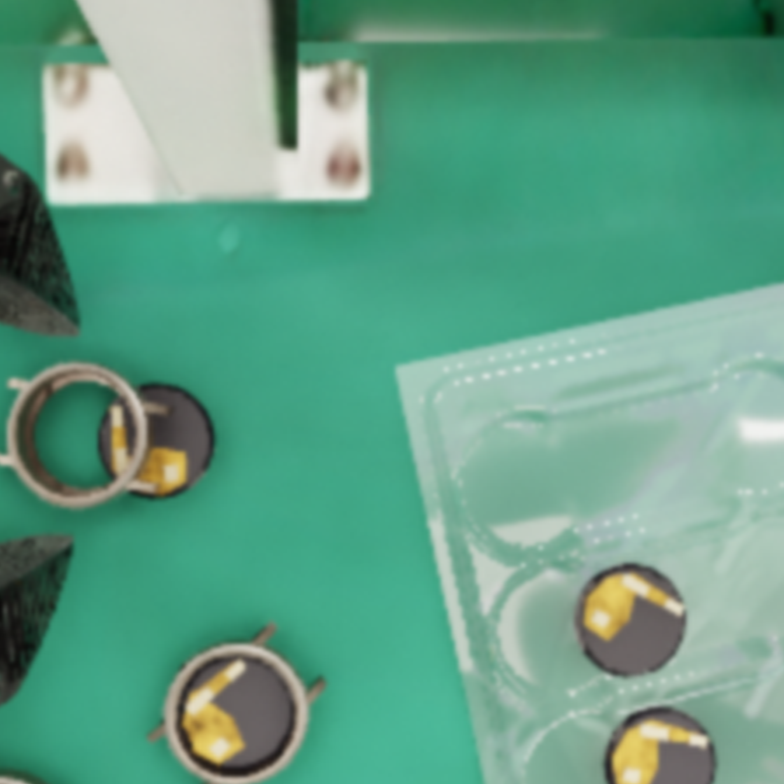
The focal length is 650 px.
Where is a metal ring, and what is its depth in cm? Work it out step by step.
Pixel: (71, 369)
Endpoints: (7, 421), (153, 448)
Size in pixels = √((153 - 7)² + (448 - 421)²) = 148 px
Real size ≈ 4.6 cm
Depth = focal length × real size / size in pixels = 650 × 4.6 / 148 = 20.2 cm
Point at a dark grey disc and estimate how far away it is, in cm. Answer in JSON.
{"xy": [680, 768], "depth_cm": 20.9}
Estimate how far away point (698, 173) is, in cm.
21.7
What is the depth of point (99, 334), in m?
0.207
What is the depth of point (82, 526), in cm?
20.7
